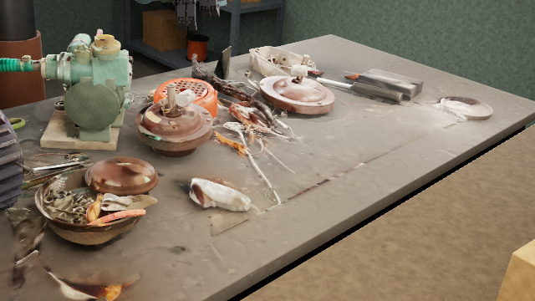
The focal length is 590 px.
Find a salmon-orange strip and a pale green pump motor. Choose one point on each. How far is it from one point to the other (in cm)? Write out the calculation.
Salmon-orange strip: at (120, 213), depth ≈ 91.7 cm
Pale green pump motor: at (88, 79), depth ≈ 112.1 cm
Difference in the image plane ≈ 26.0 cm
Depth difference = 112.1 - 91.7 = 20.4 cm
Total distance = √(difference in the image plane² + depth difference²) = √(26.0² + 20.4²) = 33.0 cm
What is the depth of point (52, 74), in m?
1.108
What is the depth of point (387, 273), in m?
0.954
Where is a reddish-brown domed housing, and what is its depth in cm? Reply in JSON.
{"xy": [178, 116], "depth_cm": 119.3}
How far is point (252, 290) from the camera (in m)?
1.013
